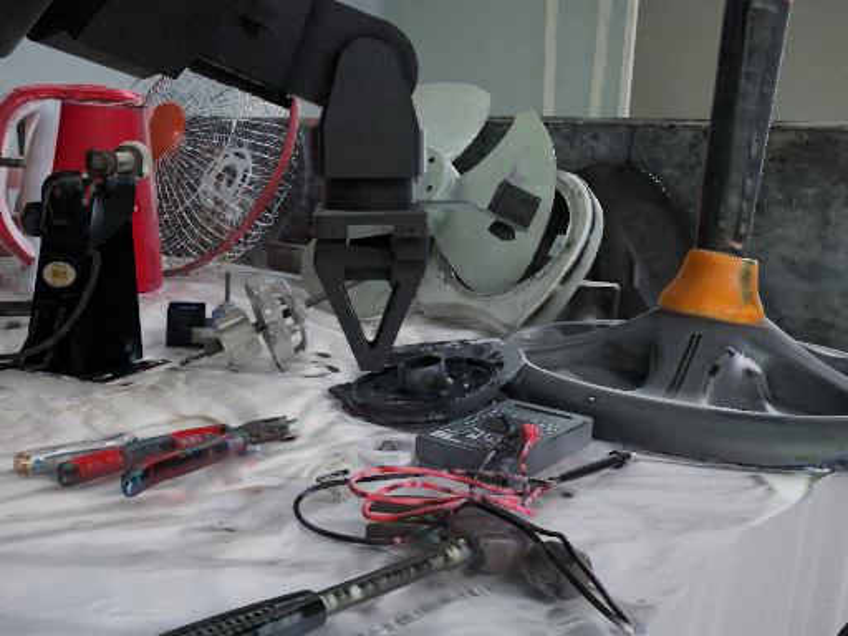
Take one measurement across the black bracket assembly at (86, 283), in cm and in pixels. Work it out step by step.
Physical span ≈ 18.4 cm
Opposite edges: (76, 170), (95, 383)
Apparent span = √((95 − 76)² + (383 − 170)²) = 214 px
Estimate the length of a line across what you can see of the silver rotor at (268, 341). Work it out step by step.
Physical span ≈ 7.1 cm
Opposite edges: (230, 312), (294, 362)
Apparent span = √((294 − 230)² + (362 − 312)²) = 81 px
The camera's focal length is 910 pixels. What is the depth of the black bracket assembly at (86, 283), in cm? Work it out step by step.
Depth = focal length × physical span / apparent span = 910 × 18.4 / 214 = 78.2 cm
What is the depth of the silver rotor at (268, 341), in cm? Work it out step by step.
Depth = focal length × physical span / apparent span = 910 × 7.1 / 81 = 79.8 cm
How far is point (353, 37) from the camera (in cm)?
50.7
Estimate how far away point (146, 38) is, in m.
0.367
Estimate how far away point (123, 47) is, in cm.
36.0
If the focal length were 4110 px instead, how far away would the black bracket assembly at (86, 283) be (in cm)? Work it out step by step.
Depth = focal length × physical span / apparent span = 4110 × 18.4 / 214 = 353.4 cm
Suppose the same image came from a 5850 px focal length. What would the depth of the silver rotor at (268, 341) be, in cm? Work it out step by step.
Depth = focal length × physical span / apparent span = 5850 × 7.1 / 81 = 512.8 cm
